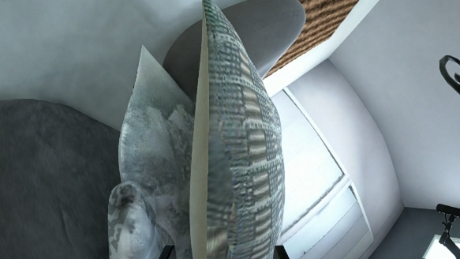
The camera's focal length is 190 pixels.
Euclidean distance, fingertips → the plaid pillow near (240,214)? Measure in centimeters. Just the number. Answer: 3.6
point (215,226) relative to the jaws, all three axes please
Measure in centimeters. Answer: 0.9 left, 1.3 up and 2.0 forward
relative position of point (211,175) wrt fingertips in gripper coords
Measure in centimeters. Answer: 1.1 left, 6.1 up and 1.9 forward
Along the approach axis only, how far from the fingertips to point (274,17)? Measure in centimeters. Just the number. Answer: 16.6
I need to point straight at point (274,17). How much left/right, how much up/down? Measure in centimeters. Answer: 8.9 right and 30.8 up
